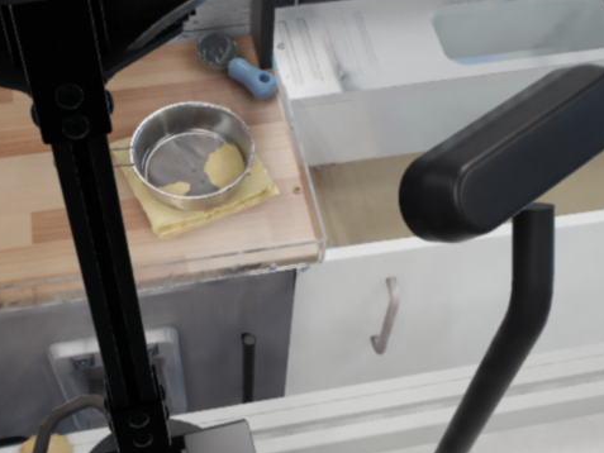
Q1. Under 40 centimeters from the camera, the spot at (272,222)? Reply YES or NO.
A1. NO

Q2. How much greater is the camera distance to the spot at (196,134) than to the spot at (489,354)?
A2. 40.0 centimeters

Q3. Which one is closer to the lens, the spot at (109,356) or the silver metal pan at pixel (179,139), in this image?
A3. The spot at (109,356)

